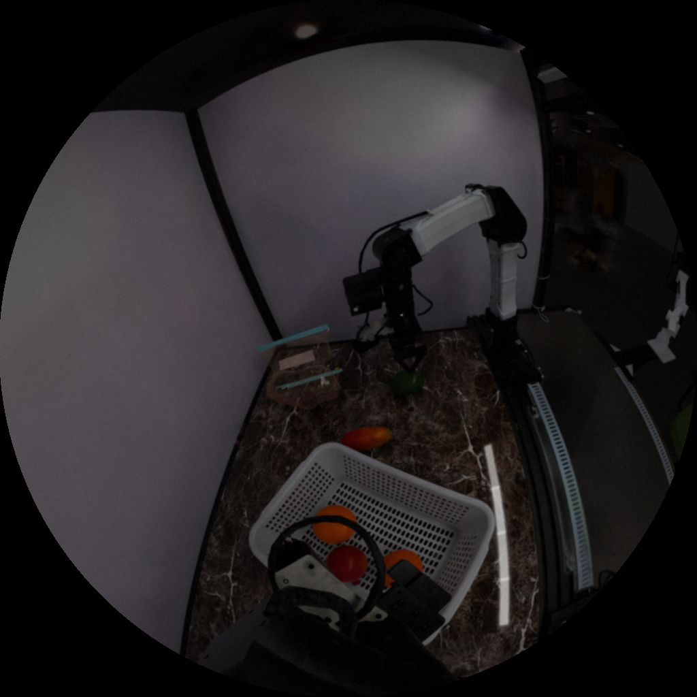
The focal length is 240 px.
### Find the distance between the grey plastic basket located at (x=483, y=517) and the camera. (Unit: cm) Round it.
26

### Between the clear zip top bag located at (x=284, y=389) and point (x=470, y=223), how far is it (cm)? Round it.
53

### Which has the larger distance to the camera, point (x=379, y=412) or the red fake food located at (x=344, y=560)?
point (x=379, y=412)

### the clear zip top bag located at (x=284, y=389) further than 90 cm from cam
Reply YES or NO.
NO.

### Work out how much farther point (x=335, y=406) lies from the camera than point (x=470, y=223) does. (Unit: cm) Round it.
28

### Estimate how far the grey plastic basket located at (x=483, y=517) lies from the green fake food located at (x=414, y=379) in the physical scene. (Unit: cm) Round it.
35

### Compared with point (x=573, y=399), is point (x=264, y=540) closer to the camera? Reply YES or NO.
YES.

